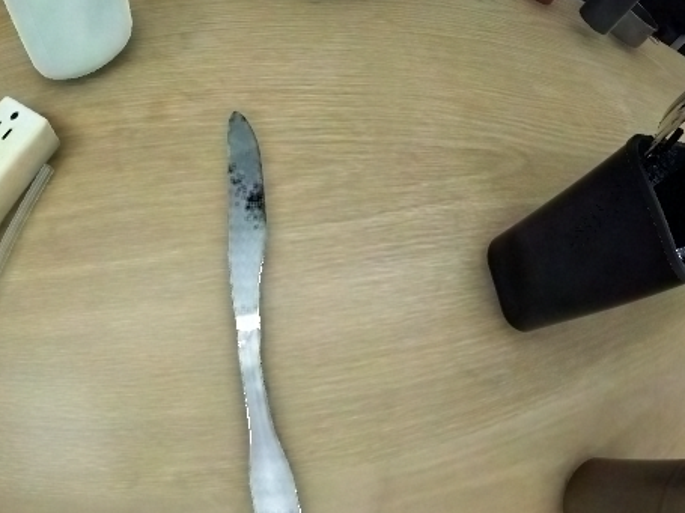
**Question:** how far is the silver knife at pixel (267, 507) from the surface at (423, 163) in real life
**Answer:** ~20.1 centimetres

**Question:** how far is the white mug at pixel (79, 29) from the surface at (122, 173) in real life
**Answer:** ~9.4 centimetres

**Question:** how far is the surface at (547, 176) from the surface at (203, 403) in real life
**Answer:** ~25.8 centimetres

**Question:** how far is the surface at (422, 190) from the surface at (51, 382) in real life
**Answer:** ~21.9 centimetres

